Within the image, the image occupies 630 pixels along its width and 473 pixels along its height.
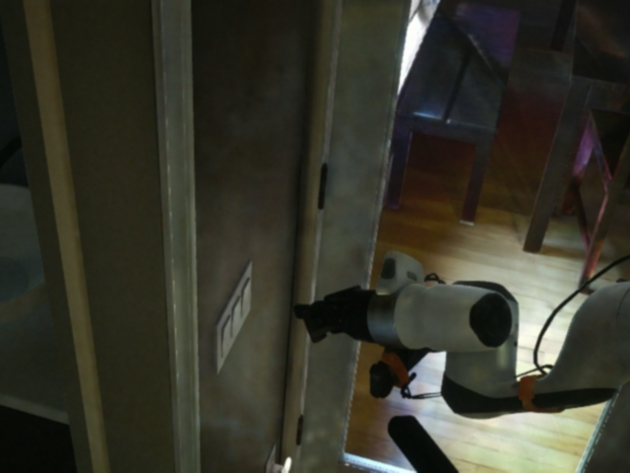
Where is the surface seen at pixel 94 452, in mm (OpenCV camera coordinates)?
(-330, 324, 1314)

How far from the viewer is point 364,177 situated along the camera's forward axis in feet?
5.453

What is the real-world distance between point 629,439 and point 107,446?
114.1 centimetres

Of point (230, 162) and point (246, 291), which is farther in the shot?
point (246, 291)

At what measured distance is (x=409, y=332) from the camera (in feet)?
3.804

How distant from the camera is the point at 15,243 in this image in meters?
1.817

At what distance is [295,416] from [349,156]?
2.502ft

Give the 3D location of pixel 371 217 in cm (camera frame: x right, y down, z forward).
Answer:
(11.0, -3.7, 171.4)

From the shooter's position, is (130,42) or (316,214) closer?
(130,42)

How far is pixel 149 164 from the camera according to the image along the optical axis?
95.6cm

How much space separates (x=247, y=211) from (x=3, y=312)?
1.740 ft

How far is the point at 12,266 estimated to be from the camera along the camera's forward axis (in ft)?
5.879

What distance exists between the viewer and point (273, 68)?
1314 millimetres

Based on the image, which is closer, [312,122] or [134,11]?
[134,11]

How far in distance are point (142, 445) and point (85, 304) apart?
0.922ft

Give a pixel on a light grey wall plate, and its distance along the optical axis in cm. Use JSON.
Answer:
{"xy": [217, 342], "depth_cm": 133.7}

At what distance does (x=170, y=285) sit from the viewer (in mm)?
1069

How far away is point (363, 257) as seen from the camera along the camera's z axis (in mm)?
1781
